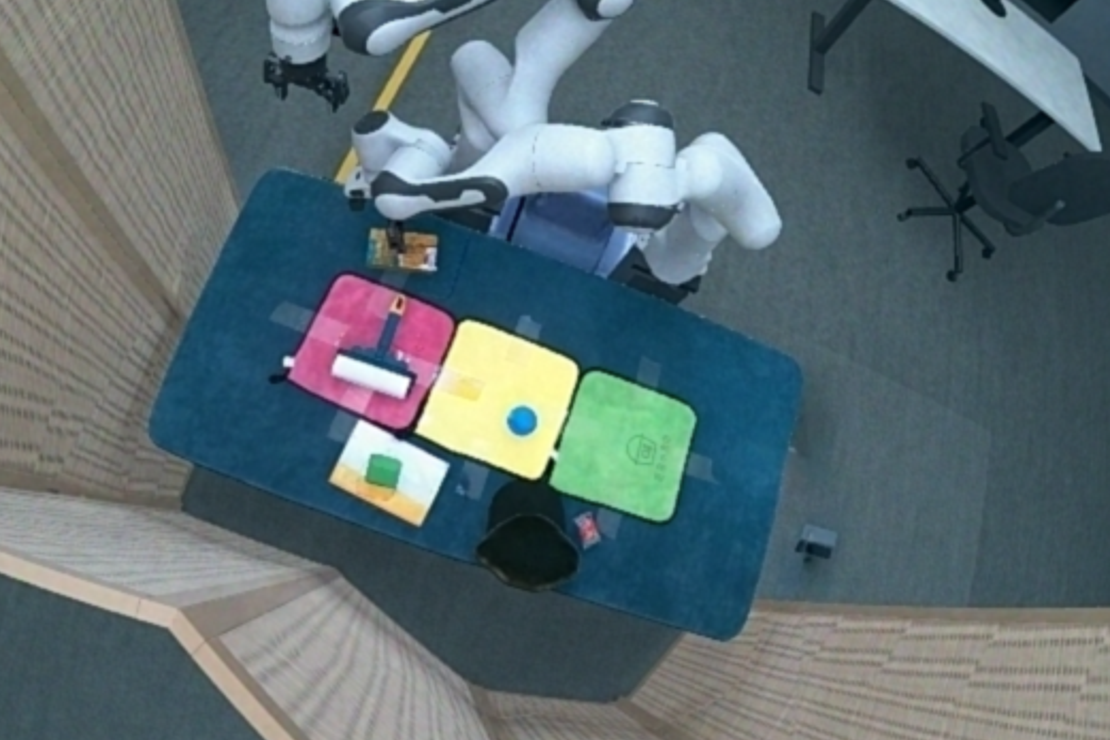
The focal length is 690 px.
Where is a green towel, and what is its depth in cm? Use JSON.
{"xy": [655, 431], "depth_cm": 149.9}
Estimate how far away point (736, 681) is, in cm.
158.0
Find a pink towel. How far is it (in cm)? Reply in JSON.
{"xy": [344, 320], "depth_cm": 146.0}
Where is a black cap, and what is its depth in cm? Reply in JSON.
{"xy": [516, 534], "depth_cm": 132.5}
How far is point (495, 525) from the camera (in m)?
1.405
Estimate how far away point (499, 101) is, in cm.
117.5
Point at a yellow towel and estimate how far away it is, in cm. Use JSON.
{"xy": [459, 404], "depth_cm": 145.4}
